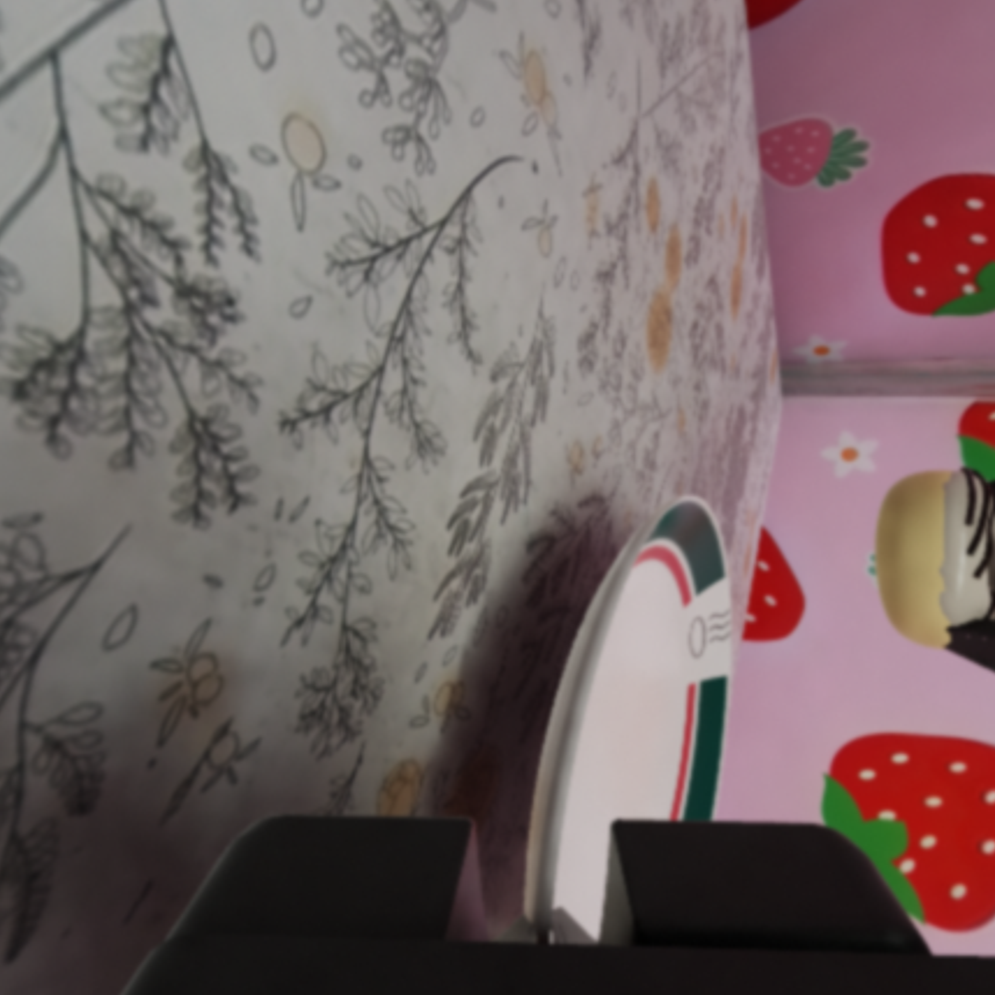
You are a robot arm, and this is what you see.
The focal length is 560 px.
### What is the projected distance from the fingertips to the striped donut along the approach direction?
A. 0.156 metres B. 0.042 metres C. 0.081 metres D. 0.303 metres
C. 0.081 metres

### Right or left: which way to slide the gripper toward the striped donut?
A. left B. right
B. right

